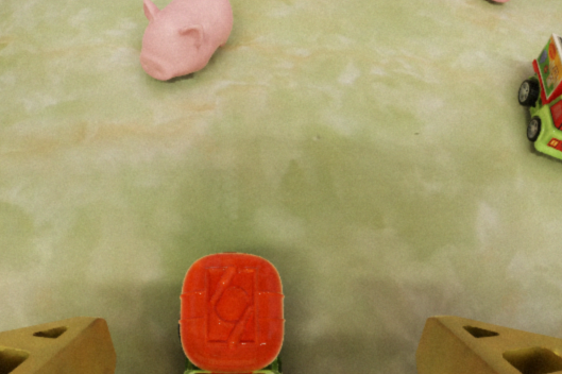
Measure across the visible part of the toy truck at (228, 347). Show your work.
Physical span ≈ 2.3 cm
Endpoints: (182, 347), (281, 347)
Apparent span = 281 − 182 = 99 px
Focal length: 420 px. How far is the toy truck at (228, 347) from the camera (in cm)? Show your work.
Depth = focal length × physical span / apparent span = 420 × 2.3 / 99 = 9.8 cm
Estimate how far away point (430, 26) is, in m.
0.199
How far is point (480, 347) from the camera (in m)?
0.062
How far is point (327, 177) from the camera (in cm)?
15.3
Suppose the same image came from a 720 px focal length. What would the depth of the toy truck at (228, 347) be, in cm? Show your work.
Depth = focal length × physical span / apparent span = 720 × 2.3 / 99 = 16.7 cm
